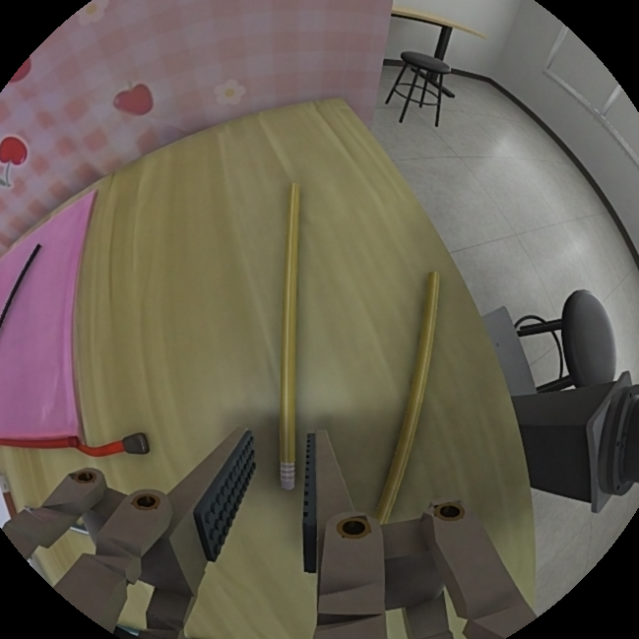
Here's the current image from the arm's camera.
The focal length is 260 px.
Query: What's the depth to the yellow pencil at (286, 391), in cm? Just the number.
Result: 12.7
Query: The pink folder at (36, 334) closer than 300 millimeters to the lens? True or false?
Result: True
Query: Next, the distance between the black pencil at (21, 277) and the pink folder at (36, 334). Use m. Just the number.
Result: 0.088
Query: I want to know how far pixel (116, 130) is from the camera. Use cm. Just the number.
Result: 14.8
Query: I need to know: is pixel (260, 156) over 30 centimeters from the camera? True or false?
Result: False
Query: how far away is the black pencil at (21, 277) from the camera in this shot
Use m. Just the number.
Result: 0.140
